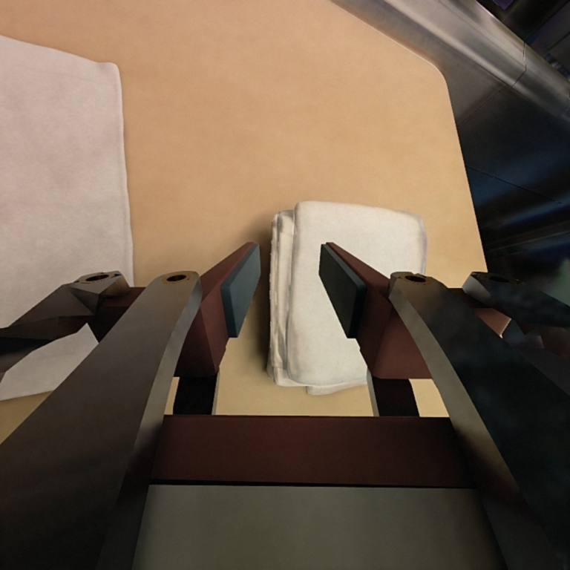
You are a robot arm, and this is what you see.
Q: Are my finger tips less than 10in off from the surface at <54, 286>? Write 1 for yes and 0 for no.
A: 1
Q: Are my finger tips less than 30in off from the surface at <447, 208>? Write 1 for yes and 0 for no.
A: 1
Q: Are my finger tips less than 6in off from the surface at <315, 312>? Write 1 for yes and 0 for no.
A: 1
